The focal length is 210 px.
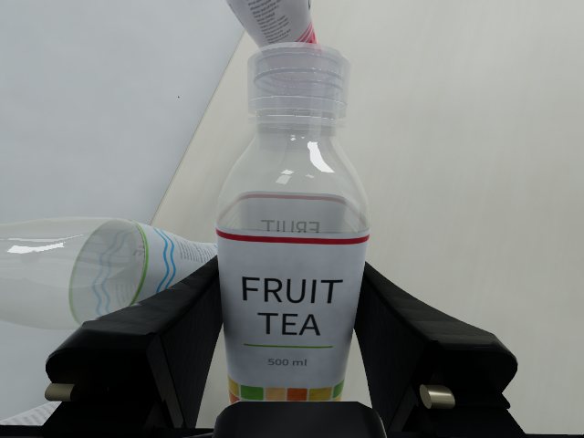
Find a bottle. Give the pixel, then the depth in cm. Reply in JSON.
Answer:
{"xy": [305, 230], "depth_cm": 7.1}

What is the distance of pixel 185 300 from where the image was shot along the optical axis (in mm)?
69

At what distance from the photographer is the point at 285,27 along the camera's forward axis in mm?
187

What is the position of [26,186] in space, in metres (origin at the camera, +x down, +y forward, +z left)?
(-0.033, 0.219, 0.274)

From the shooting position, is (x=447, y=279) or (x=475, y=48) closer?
(x=447, y=279)

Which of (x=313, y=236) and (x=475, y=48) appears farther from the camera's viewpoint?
(x=475, y=48)

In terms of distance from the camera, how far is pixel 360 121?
0.259 meters

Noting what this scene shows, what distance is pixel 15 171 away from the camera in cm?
21.0

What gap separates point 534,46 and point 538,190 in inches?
6.09

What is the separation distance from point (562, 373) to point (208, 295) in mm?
248

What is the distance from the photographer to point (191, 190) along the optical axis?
0.329 m

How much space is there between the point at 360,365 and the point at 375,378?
0.463 ft

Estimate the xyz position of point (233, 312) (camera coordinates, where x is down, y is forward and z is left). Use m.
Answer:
(0.037, 0.084, 0.023)

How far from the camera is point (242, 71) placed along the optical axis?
36.2cm

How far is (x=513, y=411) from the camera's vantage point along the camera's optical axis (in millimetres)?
154

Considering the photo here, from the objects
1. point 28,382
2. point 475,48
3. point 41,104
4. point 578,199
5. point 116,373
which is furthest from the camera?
point 28,382

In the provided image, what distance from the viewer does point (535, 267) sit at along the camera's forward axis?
171mm
